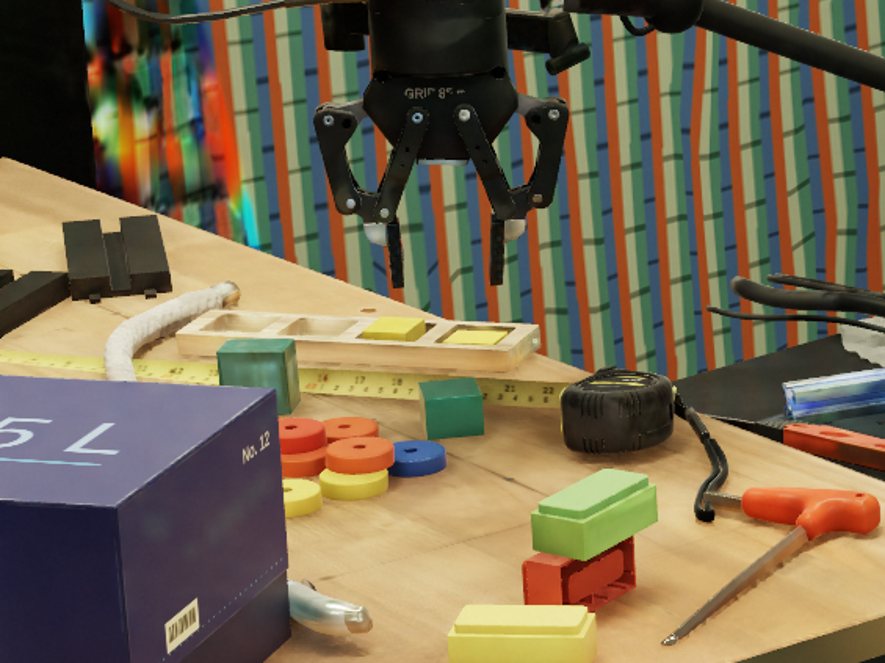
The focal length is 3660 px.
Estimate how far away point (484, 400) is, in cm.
206.8
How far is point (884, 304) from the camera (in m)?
2.624
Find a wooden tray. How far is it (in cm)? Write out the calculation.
Pixel: (339, 331)
Opposite edges: (177, 332), (538, 348)
Size in pixels = sqrt((538 - 177)^2 + (348 - 332)^2) = 361 px
Real size: about 22.1 cm
Depth = focal length * real size / size in pixels = 3660 * 22.1 / 361 = 224.1 cm
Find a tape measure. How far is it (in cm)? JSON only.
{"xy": [597, 406], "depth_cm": 196.9}
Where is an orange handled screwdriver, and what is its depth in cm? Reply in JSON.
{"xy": [780, 508], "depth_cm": 186.6}
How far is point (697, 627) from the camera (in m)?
1.738
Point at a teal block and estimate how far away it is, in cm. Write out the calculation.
Pixel: (462, 403)
Opposite edges: (420, 411), (482, 405)
Size in pixels = sqrt((482 - 420)^2 + (411 - 405)^2) = 62 px
Real size: about 3.6 cm
Depth = focal length * real size / size in pixels = 3660 * 3.6 / 62 = 212.5 cm
